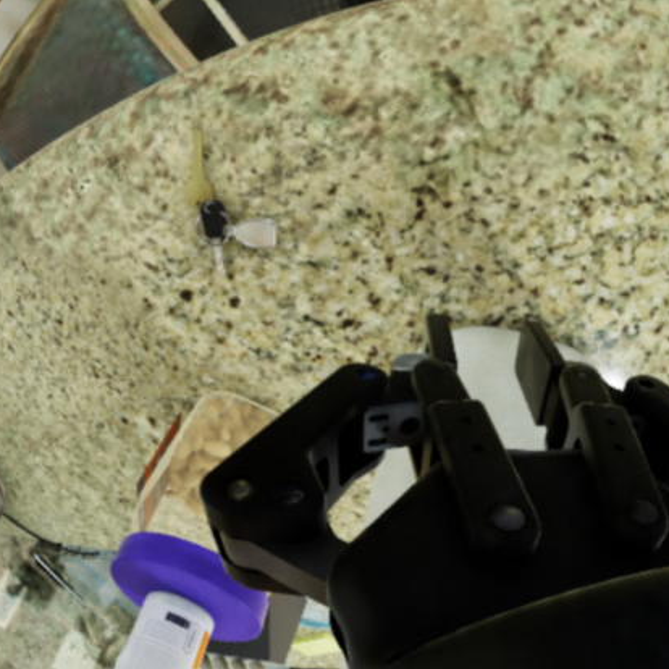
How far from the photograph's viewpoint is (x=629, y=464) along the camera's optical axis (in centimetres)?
7.6

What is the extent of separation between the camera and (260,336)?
0.36 meters

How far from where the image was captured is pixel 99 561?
70.6cm

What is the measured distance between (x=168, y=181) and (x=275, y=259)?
99 mm

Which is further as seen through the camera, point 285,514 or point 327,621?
point 327,621

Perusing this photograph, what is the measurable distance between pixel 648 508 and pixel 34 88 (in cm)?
92.1

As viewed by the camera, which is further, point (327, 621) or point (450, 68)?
point (327, 621)

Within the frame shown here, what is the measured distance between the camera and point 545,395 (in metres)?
0.13

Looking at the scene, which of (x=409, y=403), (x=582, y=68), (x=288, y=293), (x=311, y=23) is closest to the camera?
(x=409, y=403)

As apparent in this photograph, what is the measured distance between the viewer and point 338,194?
29.9 cm

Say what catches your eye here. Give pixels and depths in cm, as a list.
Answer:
- keys (254, 228): 31.6 cm
- wooden seat (84, 31): 56.6 cm

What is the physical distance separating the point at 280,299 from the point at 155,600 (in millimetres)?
230

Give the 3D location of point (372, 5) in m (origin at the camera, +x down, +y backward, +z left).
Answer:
(-0.201, -0.240, -0.016)

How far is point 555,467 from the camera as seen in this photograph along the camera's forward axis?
88 millimetres

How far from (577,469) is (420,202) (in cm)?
23.4

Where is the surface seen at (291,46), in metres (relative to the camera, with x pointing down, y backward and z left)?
(-0.179, -0.257, 0.032)

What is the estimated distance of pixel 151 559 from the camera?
0.25 m

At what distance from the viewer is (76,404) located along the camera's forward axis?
1.495ft
